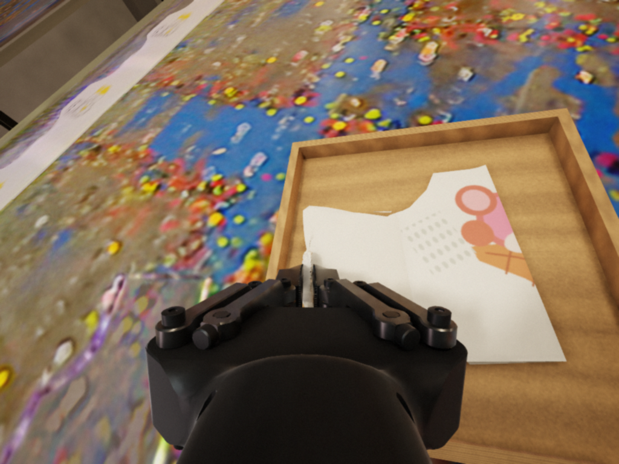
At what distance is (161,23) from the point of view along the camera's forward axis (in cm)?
63.7

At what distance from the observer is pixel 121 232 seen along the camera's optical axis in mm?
332

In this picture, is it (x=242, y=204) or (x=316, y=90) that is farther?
(x=316, y=90)

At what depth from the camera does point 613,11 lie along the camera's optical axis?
299 millimetres

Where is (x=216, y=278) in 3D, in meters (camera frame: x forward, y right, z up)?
(0.266, -0.086, -0.043)

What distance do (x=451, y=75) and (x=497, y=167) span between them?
143 mm

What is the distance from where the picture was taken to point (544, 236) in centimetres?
20.1

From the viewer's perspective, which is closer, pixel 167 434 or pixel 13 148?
pixel 167 434

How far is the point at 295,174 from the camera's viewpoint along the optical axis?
0.902 ft

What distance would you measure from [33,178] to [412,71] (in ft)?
1.871

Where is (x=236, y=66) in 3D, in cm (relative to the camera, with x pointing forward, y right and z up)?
(45.3, -11.5, 26.2)

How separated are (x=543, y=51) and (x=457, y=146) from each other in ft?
0.526

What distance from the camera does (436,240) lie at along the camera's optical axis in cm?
21.4

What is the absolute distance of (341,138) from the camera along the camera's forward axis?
0.277 metres

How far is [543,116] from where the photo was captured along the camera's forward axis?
22.9 centimetres

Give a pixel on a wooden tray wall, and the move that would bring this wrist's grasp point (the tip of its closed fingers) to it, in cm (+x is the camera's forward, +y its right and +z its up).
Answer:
[599, 209], offset (-1.7, 18.6, 3.9)

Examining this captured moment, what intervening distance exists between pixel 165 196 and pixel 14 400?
9.13 inches
